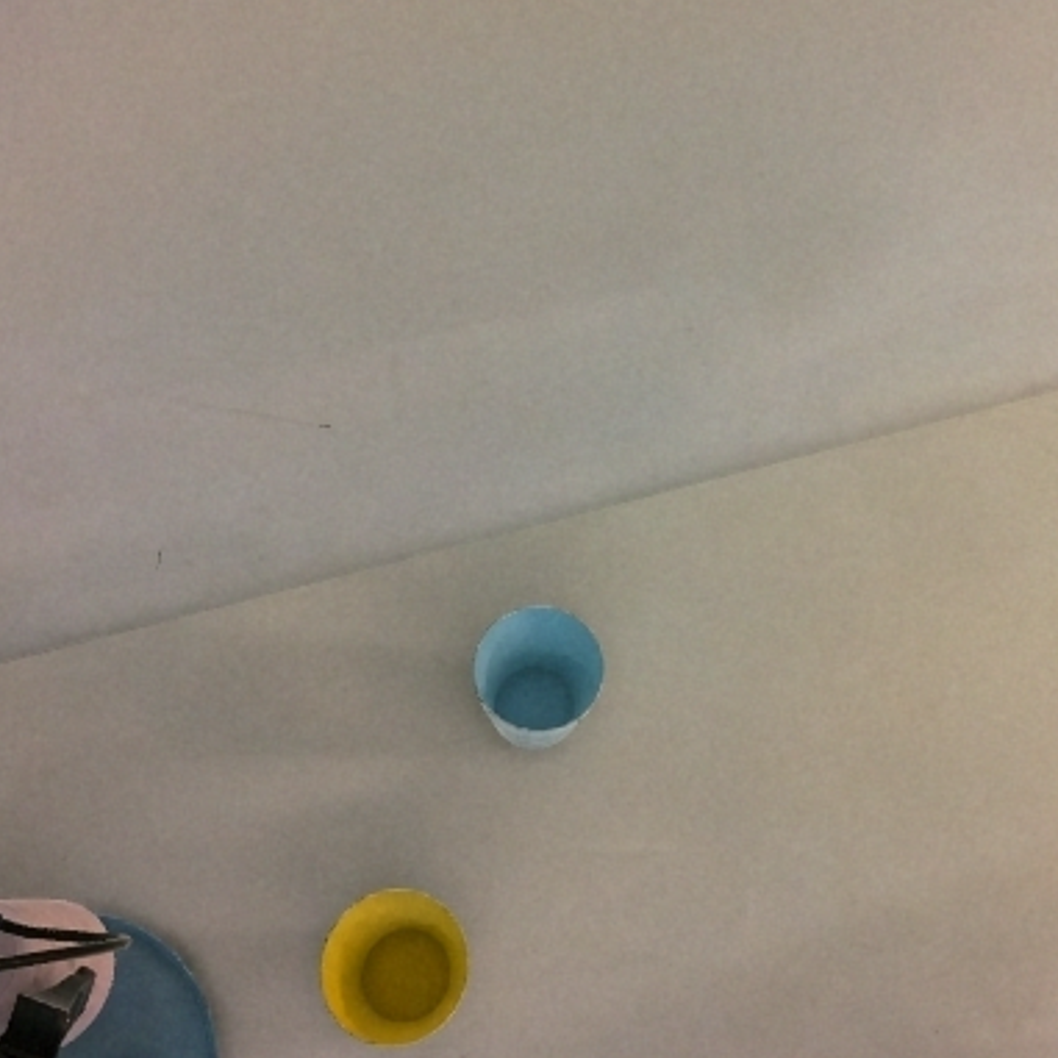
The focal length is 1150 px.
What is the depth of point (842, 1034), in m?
0.673
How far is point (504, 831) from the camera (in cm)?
70.2
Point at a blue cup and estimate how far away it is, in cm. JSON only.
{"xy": [523, 678], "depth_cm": 73.9}
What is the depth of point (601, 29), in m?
0.409
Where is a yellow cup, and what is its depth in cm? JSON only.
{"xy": [390, 1001], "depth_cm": 65.4}
